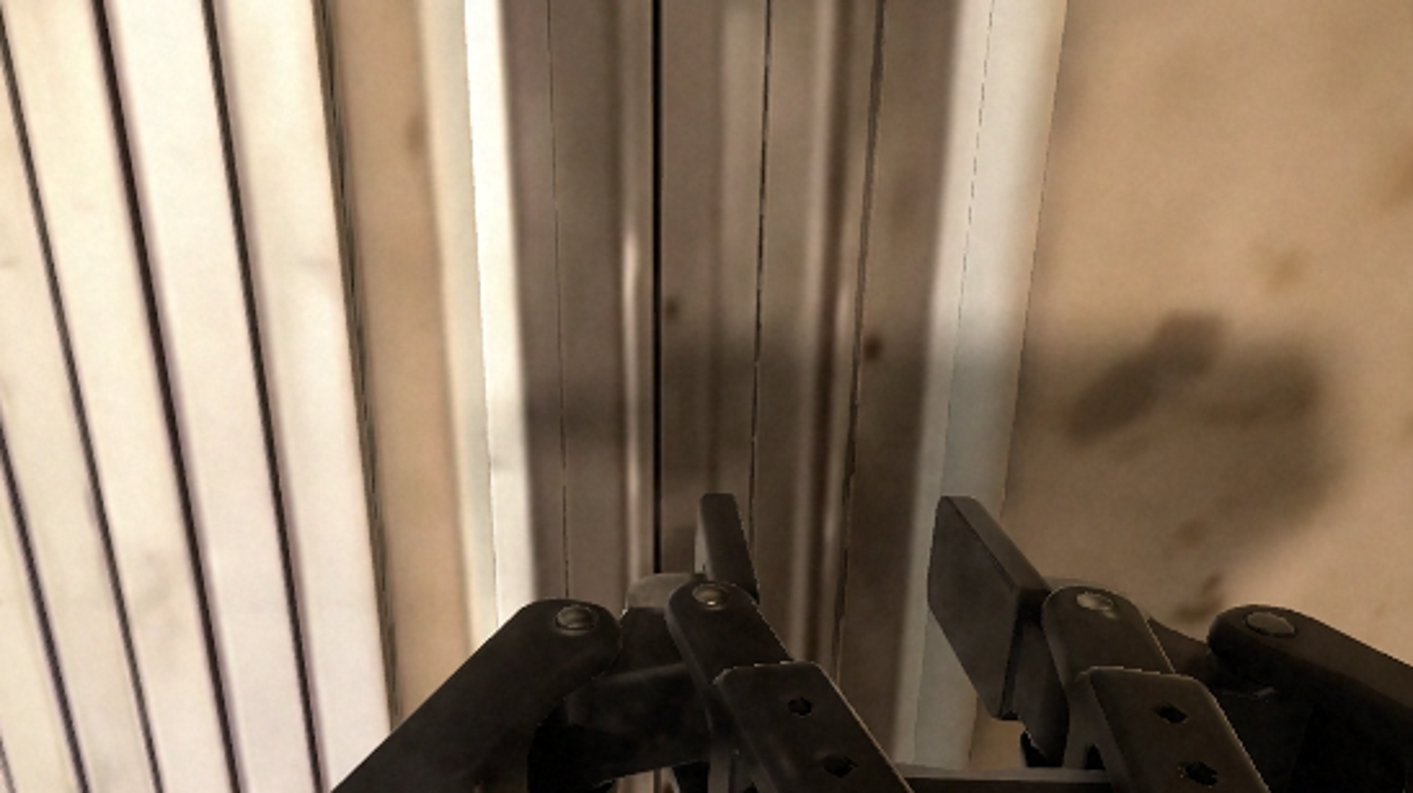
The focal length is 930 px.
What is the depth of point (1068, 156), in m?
0.210
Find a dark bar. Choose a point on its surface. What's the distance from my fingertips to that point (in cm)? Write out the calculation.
Where the fingertips would meet: pixel (830, 540), depth ≈ 16.9 cm
Dark bar: pixel (598, 365), depth ≈ 22.0 cm
Ahead = object depth − fingertip depth = 22.0 − 16.9 = 5.1 cm
Right of the fingertips ≈ -4.3 cm
Down from the fingertips ≈ -3.5 cm
Total distance = √(ahead² + right² + down²) = √(5.1² + (-4.3)² + (-3.5)²) = 7.5 cm
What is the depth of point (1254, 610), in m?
0.117
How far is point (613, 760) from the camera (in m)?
0.119
